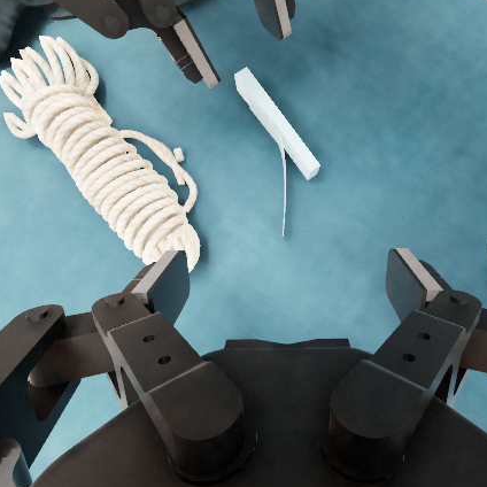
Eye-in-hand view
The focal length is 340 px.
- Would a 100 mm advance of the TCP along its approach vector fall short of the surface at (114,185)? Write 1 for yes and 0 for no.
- 0
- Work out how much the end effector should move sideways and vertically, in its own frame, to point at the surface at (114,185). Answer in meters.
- left: 0.094 m and up: 0.026 m
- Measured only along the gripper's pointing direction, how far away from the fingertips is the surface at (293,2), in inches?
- roughly 2.2 in
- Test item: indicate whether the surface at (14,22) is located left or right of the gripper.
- left
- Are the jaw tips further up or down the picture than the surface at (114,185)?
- down
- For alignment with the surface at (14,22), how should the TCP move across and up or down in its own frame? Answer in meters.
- left: 0.176 m and up: 0.118 m
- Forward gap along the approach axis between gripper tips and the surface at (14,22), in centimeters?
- roughly 11.3 cm
